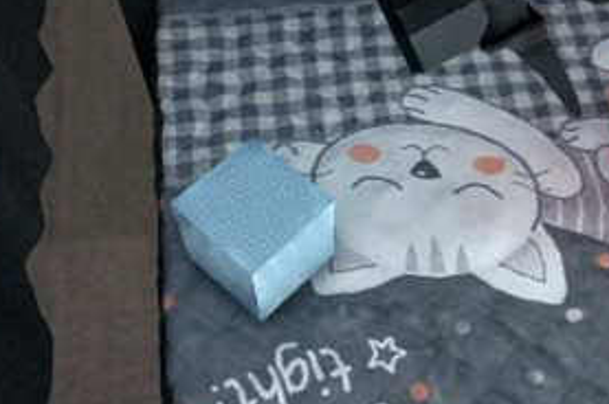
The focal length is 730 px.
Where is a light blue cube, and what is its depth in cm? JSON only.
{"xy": [262, 244], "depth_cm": 36.3}
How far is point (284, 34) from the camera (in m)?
0.501
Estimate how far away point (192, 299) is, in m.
0.416
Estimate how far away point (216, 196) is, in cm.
37.4
